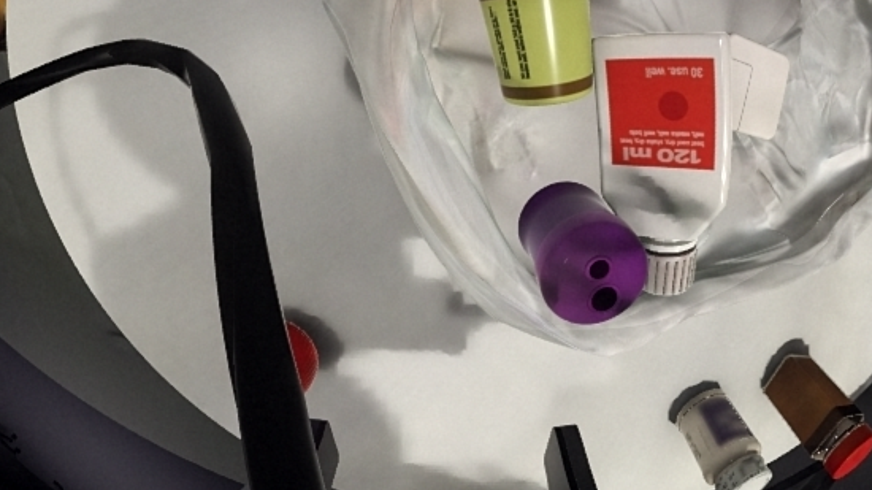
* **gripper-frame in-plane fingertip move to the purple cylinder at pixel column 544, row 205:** Right by 4.4 cm / up by 4.5 cm
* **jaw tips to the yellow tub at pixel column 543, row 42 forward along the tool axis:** 5.9 cm
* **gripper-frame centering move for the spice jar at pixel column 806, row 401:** Right by 26.6 cm / down by 10.3 cm
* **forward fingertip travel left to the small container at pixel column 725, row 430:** 6.1 cm
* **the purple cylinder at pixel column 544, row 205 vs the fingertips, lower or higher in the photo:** Higher
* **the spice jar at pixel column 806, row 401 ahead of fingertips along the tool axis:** 5.8 cm
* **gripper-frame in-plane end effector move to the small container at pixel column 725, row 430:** Right by 18.9 cm / down by 11.1 cm
